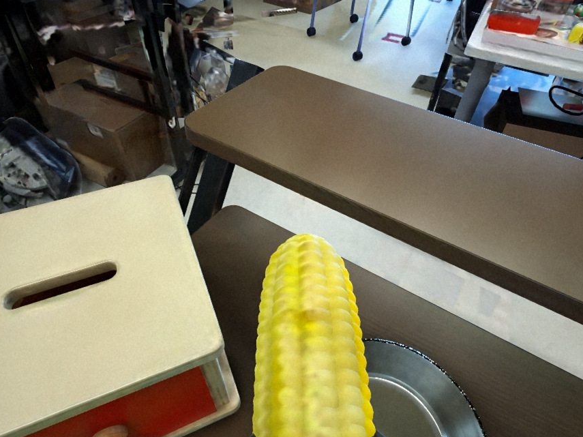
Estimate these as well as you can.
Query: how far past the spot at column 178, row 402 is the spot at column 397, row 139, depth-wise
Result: With the spot at column 178, row 402 set to zero depth, the spot at column 397, row 139 sits at 7.0 cm.
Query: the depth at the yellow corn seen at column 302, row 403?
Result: Looking through the camera, the yellow corn seen at column 302, row 403 is about 8.9 cm away.
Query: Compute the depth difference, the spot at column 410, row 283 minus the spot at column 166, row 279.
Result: The spot at column 410, row 283 sits deeper in the scene than the spot at column 166, row 279, by 97.0 cm.
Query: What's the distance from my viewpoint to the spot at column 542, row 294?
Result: Measured from the camera, the spot at column 542, row 294 is 20.3 cm away.
